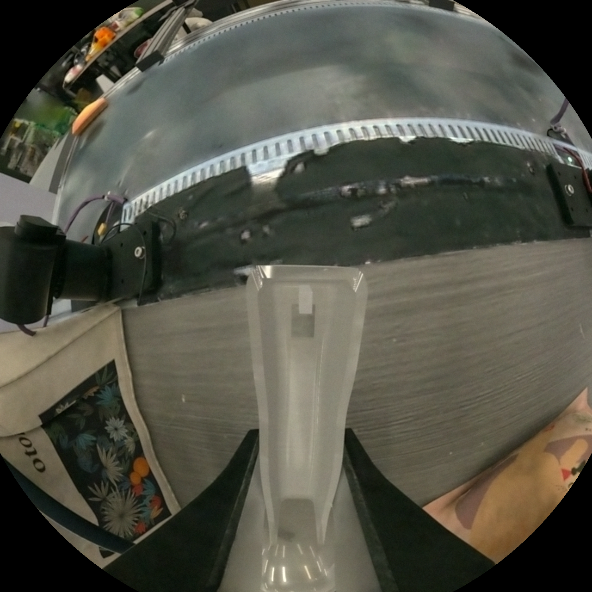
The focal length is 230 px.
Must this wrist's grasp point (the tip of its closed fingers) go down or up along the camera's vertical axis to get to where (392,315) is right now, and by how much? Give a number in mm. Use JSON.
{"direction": "up", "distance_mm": 52}

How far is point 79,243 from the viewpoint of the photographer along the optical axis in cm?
15.8

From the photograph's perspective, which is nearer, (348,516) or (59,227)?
(348,516)

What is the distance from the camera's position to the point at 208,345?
0.183 meters

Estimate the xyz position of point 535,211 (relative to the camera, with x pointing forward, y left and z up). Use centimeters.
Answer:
(12.0, -22.3, 7.9)

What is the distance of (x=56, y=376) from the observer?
0.119 meters

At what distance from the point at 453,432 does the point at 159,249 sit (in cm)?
31.4

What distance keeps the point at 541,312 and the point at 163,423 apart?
0.393 meters

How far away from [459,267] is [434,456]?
0.529 feet

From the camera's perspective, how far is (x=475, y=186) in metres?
0.136

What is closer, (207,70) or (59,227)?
(59,227)

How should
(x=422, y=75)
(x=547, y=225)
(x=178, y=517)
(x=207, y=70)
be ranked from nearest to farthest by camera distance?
(x=178, y=517)
(x=547, y=225)
(x=422, y=75)
(x=207, y=70)

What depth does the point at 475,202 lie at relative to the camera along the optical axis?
0.136 metres

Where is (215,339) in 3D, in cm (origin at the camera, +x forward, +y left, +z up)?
(18.2, 6.7, -3.6)

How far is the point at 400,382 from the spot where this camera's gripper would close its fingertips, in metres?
0.106

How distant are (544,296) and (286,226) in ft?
0.798

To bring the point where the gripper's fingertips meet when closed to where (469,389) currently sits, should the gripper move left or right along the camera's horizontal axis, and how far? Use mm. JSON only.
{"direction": "right", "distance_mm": 138}

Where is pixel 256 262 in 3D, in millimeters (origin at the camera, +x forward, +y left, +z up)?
(172, 30, 25)

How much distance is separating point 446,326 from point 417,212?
0.288ft

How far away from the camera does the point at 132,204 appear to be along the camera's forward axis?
211 millimetres

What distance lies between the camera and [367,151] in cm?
15.5

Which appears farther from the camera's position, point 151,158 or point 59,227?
point 151,158

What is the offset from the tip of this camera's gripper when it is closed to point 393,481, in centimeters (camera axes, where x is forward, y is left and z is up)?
(6.9, -8.6, -10.1)

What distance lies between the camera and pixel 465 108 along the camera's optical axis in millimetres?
134

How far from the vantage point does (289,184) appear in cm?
16.8

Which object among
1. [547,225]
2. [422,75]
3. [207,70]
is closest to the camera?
[547,225]

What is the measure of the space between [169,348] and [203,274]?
82 millimetres
